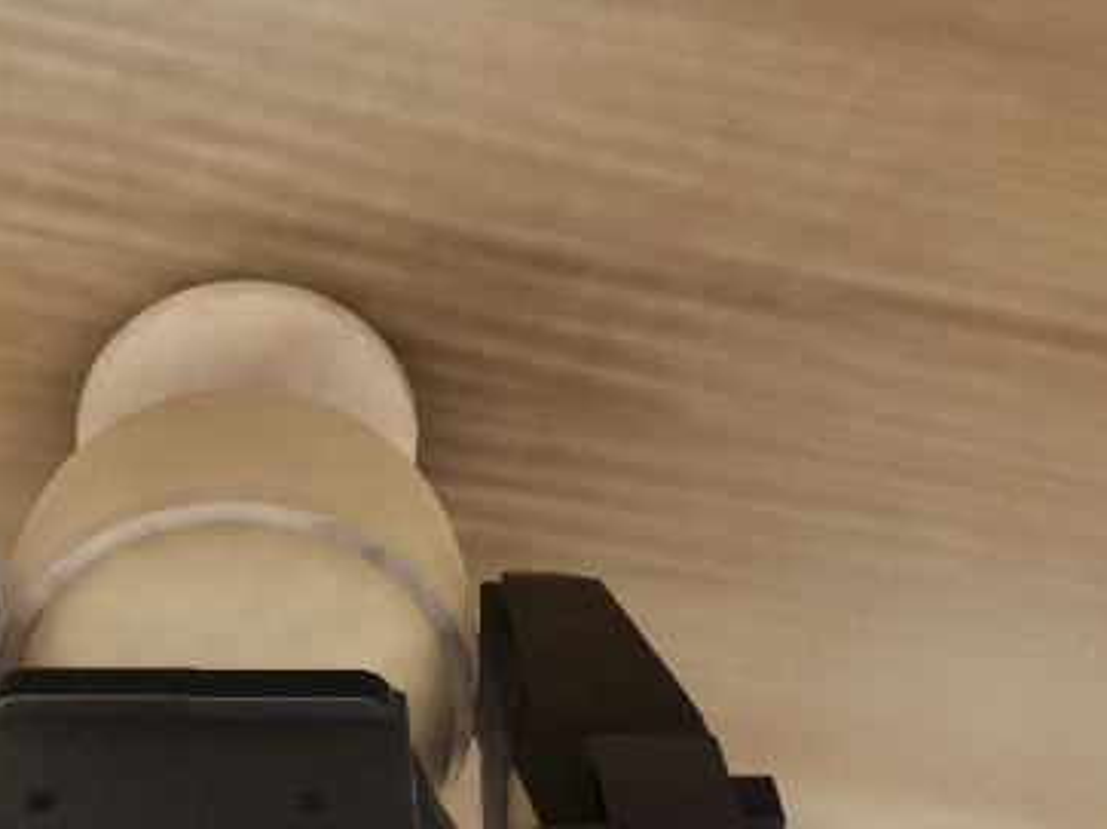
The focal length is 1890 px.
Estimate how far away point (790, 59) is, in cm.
21.5
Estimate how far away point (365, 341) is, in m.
0.22
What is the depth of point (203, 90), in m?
0.22
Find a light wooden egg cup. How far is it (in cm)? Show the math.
Pixel: (344, 432)
Opposite edges: (61, 465), (464, 569)
Size in pixels = √((464 - 61)² + (569 - 465)²) = 416 px
True size ≈ 4.1 cm
Depth = focal length · true size / size in pixels = 1890 · 4.1 / 416 = 18.6 cm
